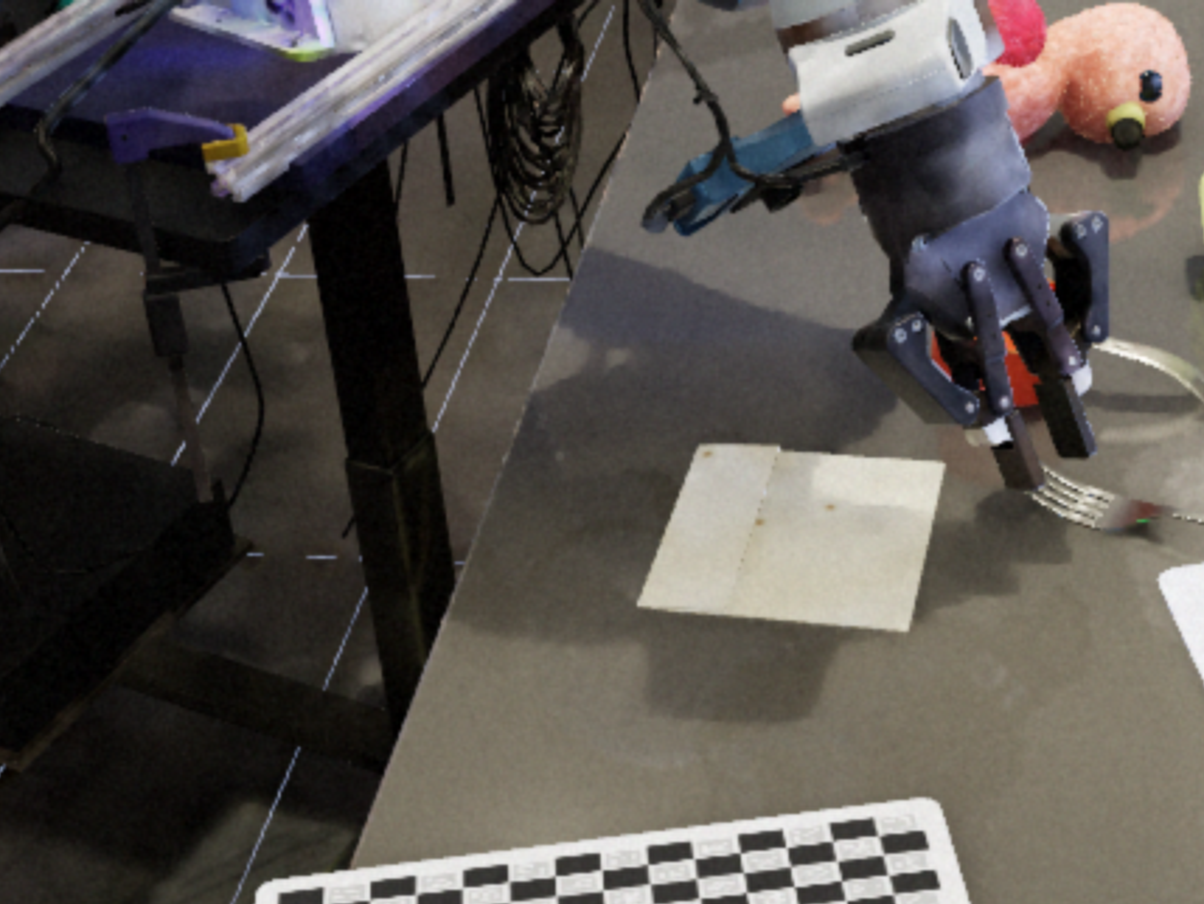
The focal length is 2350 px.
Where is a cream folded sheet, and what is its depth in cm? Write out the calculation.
Location: (820, 546)
Opposite edges: (668, 524), (925, 547)
Apparent size = √((925 − 668)² + (547 − 524)²) = 258 px
True size ≈ 12.3 cm
Distance from the camera = focal length × true size ÷ apparent size = 2350 × 12.3 ÷ 258 = 112.0 cm
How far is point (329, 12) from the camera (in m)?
1.677
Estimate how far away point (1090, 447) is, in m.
1.049
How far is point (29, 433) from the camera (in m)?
2.516
